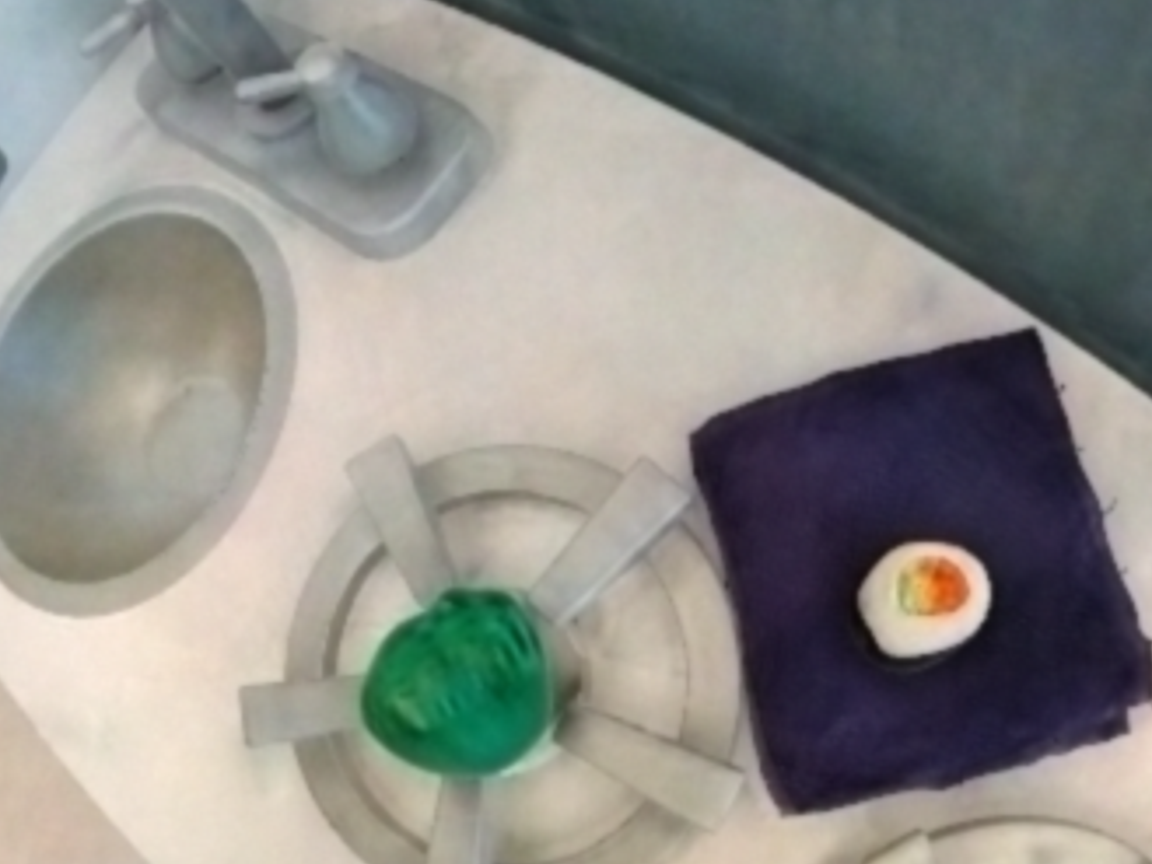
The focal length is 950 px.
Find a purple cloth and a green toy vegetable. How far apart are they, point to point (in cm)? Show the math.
Purple cloth: pixel (1062, 676), depth ≈ 22.8 cm
Green toy vegetable: pixel (460, 648), depth ≈ 20.8 cm
Gap across the image ≈ 15.1 cm
Depth gap = 22.8 − 20.8 = 2.0 cm
Total distance = √(gap across the image² + depth gap²) = √(15.1² + 2.0²) = 15.2 cm
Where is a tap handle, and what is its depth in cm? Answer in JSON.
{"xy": [355, 131], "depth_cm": 25.7}
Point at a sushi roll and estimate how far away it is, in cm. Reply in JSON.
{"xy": [943, 613], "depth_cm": 20.8}
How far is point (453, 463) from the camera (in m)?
0.26
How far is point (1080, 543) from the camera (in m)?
0.23
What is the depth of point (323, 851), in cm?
26.2
